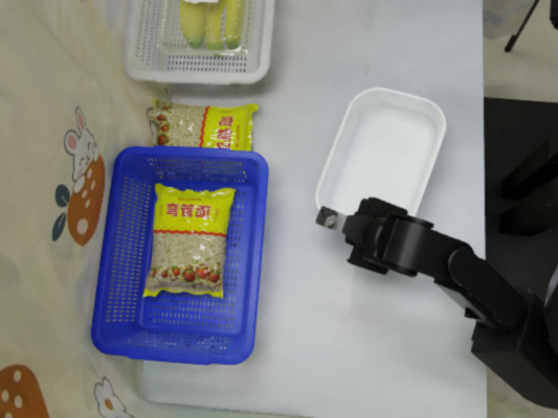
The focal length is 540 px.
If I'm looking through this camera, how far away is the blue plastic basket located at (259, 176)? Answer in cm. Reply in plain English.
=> The blue plastic basket located at (259, 176) sits about 90 centimeters away.
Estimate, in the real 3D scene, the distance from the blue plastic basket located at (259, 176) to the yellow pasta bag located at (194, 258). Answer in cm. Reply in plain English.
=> Just about 19 centimeters.
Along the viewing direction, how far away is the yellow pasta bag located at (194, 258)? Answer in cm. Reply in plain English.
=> 95 centimeters, roughly.
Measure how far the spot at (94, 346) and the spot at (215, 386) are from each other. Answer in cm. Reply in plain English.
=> Best guess: 22 centimeters.
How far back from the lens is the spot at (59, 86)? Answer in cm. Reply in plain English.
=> Somewhere near 67 centimeters.
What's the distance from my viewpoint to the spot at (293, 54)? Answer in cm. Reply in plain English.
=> About 105 centimeters from the camera.
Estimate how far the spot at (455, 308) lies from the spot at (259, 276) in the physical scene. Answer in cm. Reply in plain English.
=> My estimate is 34 centimeters.
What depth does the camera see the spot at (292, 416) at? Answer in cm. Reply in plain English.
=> Estimated at 92 centimeters.
